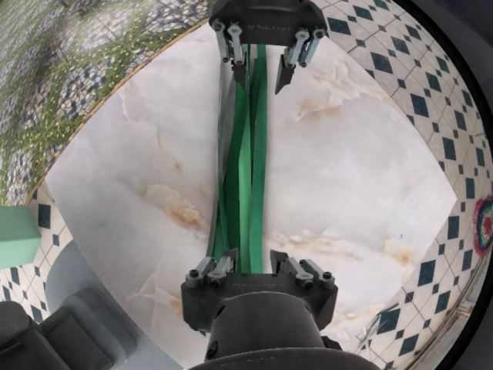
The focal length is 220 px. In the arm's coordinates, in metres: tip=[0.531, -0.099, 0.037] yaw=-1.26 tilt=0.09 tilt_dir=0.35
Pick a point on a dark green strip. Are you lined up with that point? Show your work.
Dark green strip: pixel (253, 87)
Where the gripper would land: (252, 243)
Error right in the image ≈ -0.004 m
Error up in the image ≈ 0.225 m
Image right, in the arm's axes = (cos(yaw), sin(yaw)) = (cos(-1.26), sin(-1.26)) = (0.306, -0.952)
Image up, in the arm's axes = (-sin(yaw), cos(yaw)) = (0.952, 0.306)
Move = error right × image right + error up × image up = -0.004 × (0.306, -0.952) + 0.225 × (0.952, 0.306) = (0.213, 0.073) m
Goal = tip + move = (0.531, -0.099) + (0.213, 0.073) = (0.744, -0.026) m
Distance to move = √(0.213² + 0.073²) = 0.225 m
Lined up (within 0.02 m)? 0.225 ≥ 0.02, so no
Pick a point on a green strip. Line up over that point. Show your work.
Green strip: pixel (233, 171)
Where the gripper would land: (252, 243)
Error right in the image ≈ -0.028 m
Error up in the image ≈ 0.094 m
Image right, in the arm's axes = (cos(yaw), sin(yaw)) = (cos(-1.26), sin(-1.26)) = (0.306, -0.952)
Image up, in the arm's axes = (-sin(yaw), cos(yaw)) = (0.952, 0.306)
Move = error right × image right + error up × image up = -0.028 × (0.306, -0.952) + 0.094 × (0.952, 0.306) = (0.081, 0.055) m
Goal = tip + move = (0.531, -0.099) + (0.081, 0.055) = (0.612, -0.044) m
Distance to move = √(0.081² + 0.055²) = 0.098 m
Lined up before the move (within 0.02 m)? 0.098 ≥ 0.02, so no
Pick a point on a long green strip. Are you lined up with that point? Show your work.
Long green strip: pixel (258, 196)
Where the gripper would land: (252, 243)
Error right in the image ≈ 0.007 m
Error up in the image ≈ 0.063 m
Image right, in the arm's axes = (cos(yaw), sin(yaw)) = (cos(-1.26), sin(-1.26)) = (0.306, -0.952)
Image up, in the arm's axes = (-sin(yaw), cos(yaw)) = (0.952, 0.306)
Move = error right × image right + error up × image up = 0.007 × (0.306, -0.952) + 0.063 × (0.952, 0.306) = (0.062, 0.013) m
Goal = tip + move = (0.531, -0.099) + (0.062, 0.013) = (0.593, -0.086) m
Distance to move = √(0.062² + 0.013²) = 0.063 m
Lined up (within 0.02 m)? 0.063 ≥ 0.02, so no
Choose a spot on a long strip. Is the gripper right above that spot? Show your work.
Long strip: pixel (215, 213)
Where the gripper would land: (252, 243)
Error right in the image ≈ -0.050 m
Error up in the image ≈ 0.038 m
Image right, in the arm's axes = (cos(yaw), sin(yaw)) = (cos(-1.26), sin(-1.26)) = (0.306, -0.952)
Image up, in the arm's axes = (-sin(yaw), cos(yaw)) = (0.952, 0.306)
Move = error right × image right + error up × image up = -0.050 × (0.306, -0.952) + 0.038 × (0.952, 0.306) = (0.021, 0.059) m
Goal = tip + move = (0.531, -0.099) + (0.021, 0.059) = (0.552, -0.040) m
Distance to move = √(0.021² + 0.059²) = 0.063 m
Lined up (within 0.02 m)? 0.063 ≥ 0.02, so no
